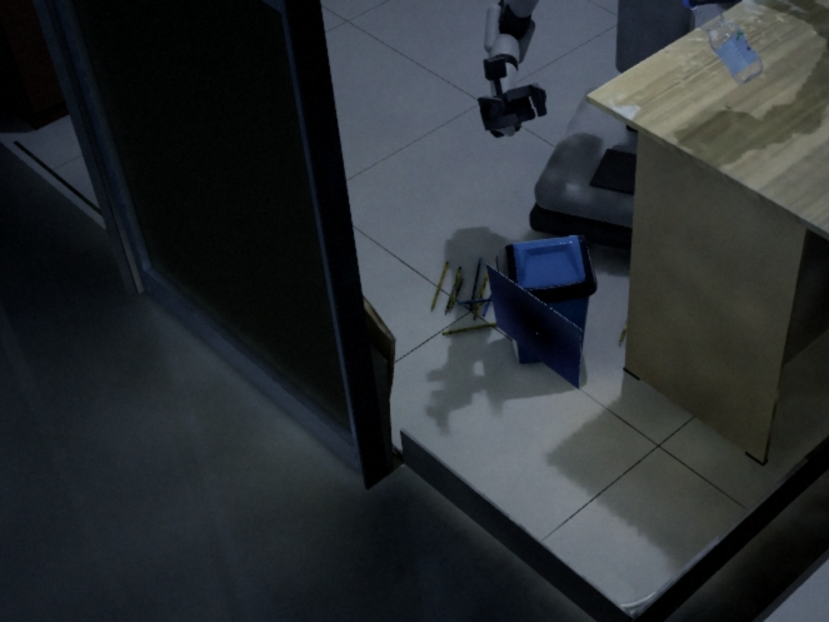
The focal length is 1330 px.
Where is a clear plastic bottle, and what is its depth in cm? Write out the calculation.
Pixel: (740, 58)
Edge pixels: (706, 5), (752, 78)
Size in the image = sqrt((752 - 706)^2 + (78 - 5)^2) = 86 px
Real size ≈ 15.7 cm
Depth = focal length * real size / size in the image = 1330 * 15.7 / 86 = 242.8 cm
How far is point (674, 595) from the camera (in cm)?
256.3
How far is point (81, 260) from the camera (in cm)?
333.0
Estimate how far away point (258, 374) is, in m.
2.977
